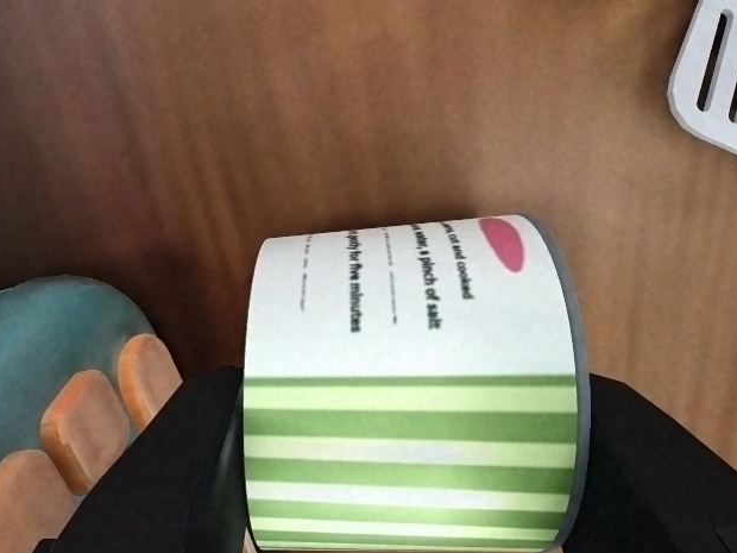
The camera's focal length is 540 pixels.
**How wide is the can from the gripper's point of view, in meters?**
around 0.051 meters

